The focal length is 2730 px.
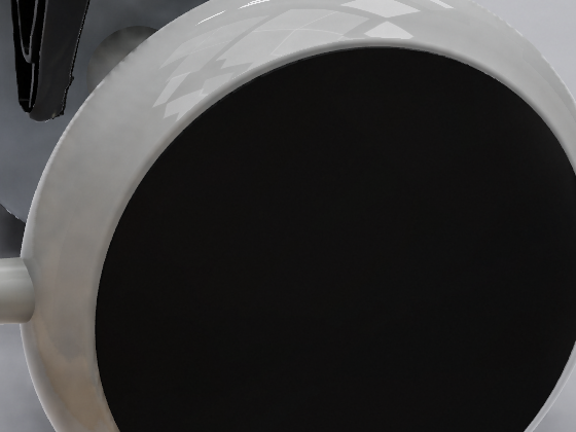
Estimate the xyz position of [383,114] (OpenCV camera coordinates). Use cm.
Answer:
(1.8, -1.9, 51.4)

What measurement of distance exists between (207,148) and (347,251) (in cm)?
3.7

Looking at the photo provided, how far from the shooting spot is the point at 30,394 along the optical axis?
0.609 m

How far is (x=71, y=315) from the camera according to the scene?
51.0 centimetres

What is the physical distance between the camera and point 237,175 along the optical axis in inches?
19.98

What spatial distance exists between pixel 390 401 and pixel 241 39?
8.1cm

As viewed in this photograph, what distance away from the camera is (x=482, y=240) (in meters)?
0.531

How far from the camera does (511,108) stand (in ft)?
1.715

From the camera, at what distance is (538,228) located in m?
0.534

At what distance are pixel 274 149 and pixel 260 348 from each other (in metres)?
0.040

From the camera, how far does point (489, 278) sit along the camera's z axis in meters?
0.534

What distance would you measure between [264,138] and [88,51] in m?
0.143

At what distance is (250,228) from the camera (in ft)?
1.681

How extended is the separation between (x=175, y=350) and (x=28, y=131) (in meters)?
0.141

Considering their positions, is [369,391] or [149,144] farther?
[369,391]

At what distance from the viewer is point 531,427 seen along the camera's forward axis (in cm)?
55.6

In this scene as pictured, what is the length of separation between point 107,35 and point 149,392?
14.6 cm

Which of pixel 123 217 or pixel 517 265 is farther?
pixel 517 265

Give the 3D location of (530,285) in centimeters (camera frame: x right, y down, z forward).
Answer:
(4.8, 1.4, 53.8)

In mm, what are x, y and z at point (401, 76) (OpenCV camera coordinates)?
(21, -26, 512)
